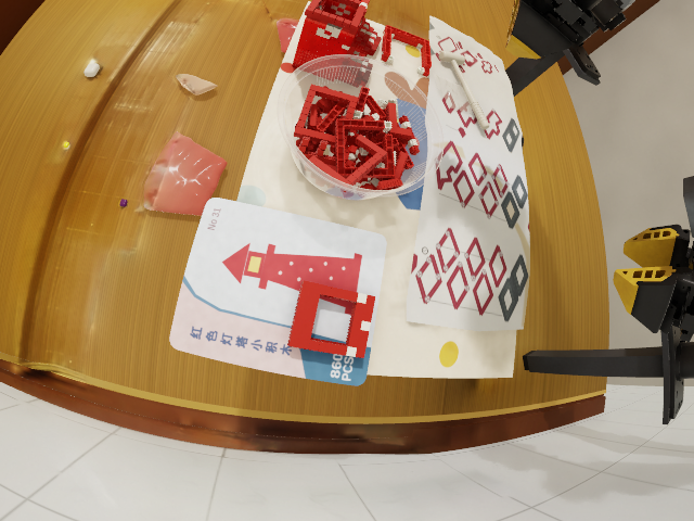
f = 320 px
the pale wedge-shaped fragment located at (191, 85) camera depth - 546 mm.
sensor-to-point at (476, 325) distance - 341 mm.
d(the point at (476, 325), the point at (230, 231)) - 280 mm.
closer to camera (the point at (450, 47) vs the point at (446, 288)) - The point at (446, 288).
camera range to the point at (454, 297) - 338 mm.
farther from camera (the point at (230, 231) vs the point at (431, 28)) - The point at (431, 28).
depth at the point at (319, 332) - 288 mm.
